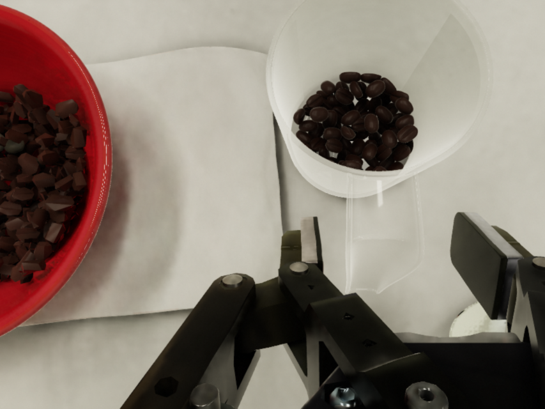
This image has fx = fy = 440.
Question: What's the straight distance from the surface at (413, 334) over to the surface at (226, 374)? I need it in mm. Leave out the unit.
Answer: 44

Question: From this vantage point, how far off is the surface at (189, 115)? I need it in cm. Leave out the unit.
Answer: 24.2

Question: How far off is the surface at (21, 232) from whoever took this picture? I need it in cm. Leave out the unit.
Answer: 19.1

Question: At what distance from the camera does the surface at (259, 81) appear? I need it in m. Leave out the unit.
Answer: 0.243

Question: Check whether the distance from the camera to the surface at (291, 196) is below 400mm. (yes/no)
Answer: yes

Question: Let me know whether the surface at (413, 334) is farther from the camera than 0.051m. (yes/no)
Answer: yes

